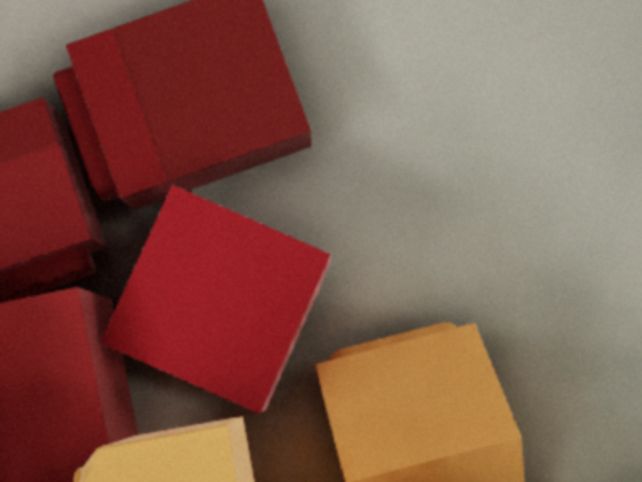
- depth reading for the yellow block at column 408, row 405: 20.1 centimeters
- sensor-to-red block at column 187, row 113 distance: 21.4 centimeters
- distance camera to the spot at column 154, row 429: 22.3 centimeters
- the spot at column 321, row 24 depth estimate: 23.3 centimeters
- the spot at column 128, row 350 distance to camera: 20.1 centimeters
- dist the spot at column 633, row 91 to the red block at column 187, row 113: 9.1 centimeters
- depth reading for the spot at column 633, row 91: 23.1 centimeters
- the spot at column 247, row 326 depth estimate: 20.2 centimeters
